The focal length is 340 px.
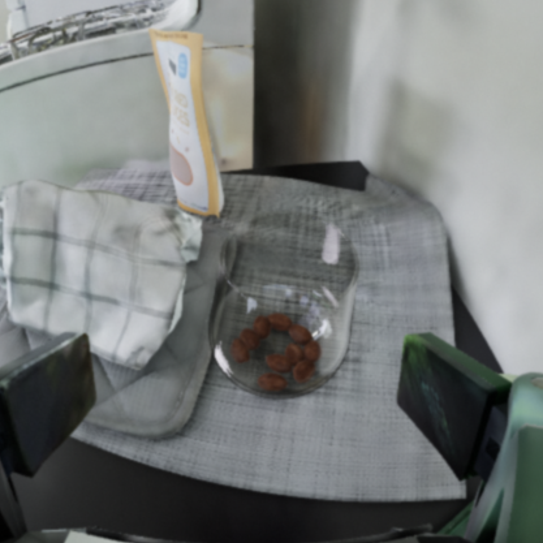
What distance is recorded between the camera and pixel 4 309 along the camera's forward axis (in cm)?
25.1

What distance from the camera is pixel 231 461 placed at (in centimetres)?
19.7

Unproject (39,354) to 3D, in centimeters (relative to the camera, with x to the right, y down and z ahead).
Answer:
(-5.0, 1.8, 6.1)

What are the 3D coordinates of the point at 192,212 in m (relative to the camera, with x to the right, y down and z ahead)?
(-0.085, -0.063, 0.359)

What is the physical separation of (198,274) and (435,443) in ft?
0.82

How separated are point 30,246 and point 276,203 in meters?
0.25

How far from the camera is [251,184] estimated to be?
398 mm

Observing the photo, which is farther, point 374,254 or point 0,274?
point 374,254

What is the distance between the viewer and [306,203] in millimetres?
377

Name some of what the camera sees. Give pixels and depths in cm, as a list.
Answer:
- white checkered towel (115, 287): 22.3 cm
- clear glass cup (276, 257): 23.0 cm

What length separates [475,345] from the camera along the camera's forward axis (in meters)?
0.26

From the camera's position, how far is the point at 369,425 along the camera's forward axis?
0.710 ft

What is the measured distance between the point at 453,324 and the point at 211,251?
9.06 inches

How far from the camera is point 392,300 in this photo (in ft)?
0.95

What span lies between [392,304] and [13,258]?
1.031 ft

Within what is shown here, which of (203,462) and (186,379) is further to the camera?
(186,379)

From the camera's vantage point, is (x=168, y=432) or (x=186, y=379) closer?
(x=168, y=432)

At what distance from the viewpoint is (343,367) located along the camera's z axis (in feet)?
0.81
